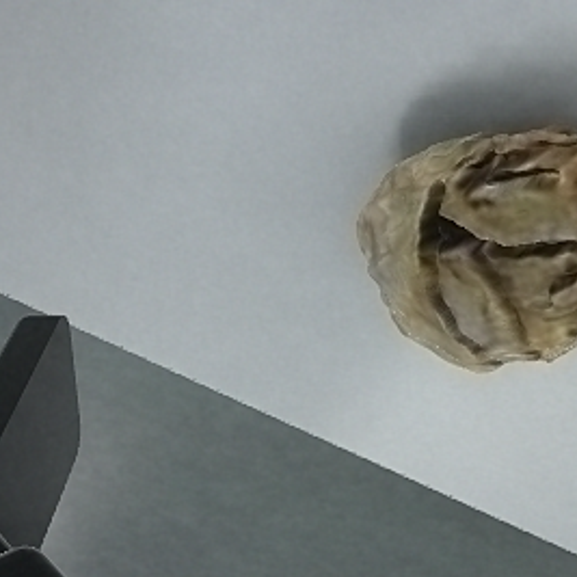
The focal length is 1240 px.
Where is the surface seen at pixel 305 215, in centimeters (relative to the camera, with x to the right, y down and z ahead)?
(0.5, -2.2, 36.2)

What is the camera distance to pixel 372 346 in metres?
0.399

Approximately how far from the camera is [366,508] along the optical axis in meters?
1.882

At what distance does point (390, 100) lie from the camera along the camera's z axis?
32.2 centimetres

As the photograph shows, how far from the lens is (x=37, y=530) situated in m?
0.159

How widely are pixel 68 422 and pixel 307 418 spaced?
0.876 ft

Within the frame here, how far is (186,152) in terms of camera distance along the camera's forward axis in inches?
13.93

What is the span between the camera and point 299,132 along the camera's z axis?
338 millimetres

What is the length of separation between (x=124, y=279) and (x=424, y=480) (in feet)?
0.433

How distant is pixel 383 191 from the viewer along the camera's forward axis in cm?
30.9

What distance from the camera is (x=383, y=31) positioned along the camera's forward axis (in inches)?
12.06

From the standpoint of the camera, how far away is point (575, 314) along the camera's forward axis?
0.302 m

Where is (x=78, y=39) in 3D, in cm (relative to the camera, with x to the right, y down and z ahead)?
(-5.6, -6.6, 33.2)

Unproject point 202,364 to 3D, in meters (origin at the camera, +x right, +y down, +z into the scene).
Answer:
(-0.029, 0.025, 0.427)

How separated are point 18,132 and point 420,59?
0.124 meters
